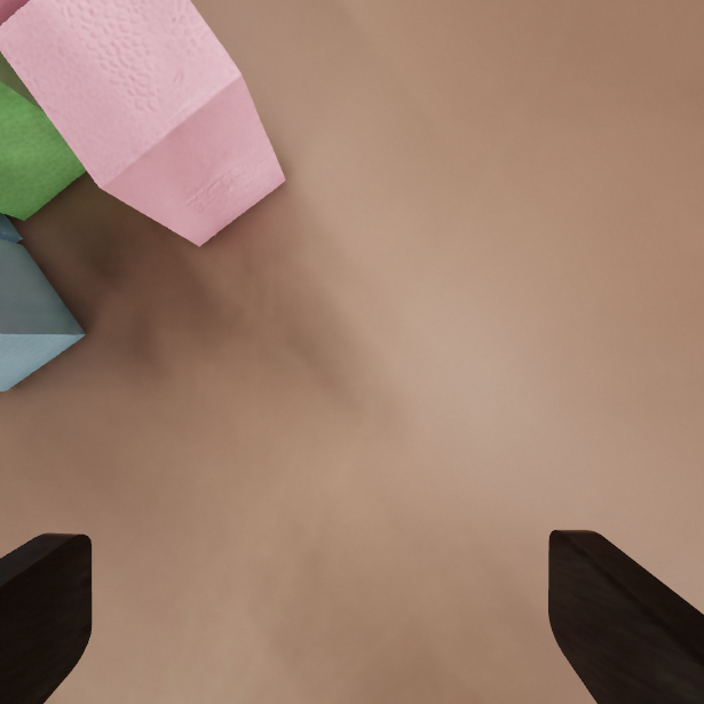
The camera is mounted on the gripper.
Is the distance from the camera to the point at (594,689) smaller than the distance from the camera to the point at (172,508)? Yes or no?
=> yes
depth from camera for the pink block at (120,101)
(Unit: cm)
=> 9.1 cm
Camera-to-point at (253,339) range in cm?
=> 15.7 cm
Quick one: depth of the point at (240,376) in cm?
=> 15.8 cm
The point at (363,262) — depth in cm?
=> 15.4 cm
